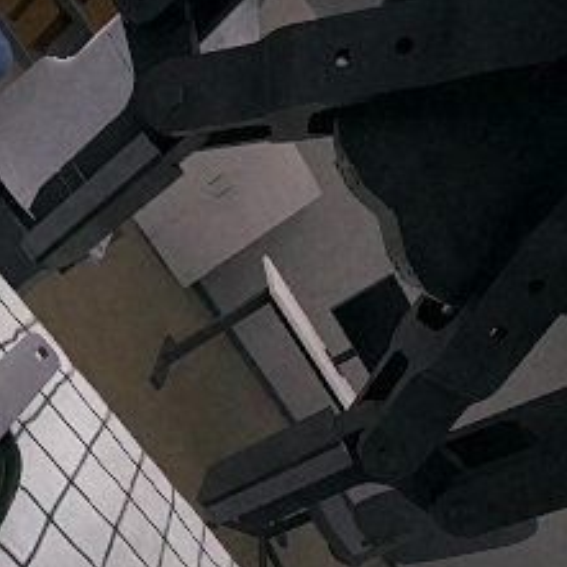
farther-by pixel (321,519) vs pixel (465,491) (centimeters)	173.8
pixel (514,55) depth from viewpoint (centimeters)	9.1
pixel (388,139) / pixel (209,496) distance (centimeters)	8.2
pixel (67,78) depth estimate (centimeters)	41.9
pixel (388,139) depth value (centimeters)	10.0
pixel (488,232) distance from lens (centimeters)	10.2
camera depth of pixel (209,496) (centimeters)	10.7
